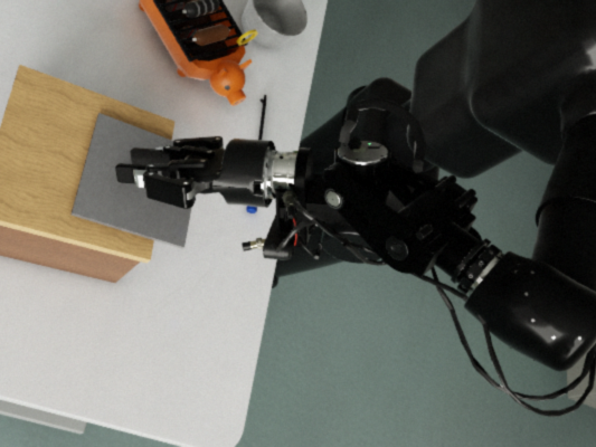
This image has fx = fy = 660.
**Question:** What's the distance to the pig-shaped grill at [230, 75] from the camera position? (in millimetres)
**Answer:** Approximately 1027 mm.

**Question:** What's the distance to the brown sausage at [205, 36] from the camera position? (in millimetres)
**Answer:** Approximately 1008 mm.

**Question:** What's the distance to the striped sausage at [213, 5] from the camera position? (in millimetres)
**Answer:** Approximately 1039 mm.

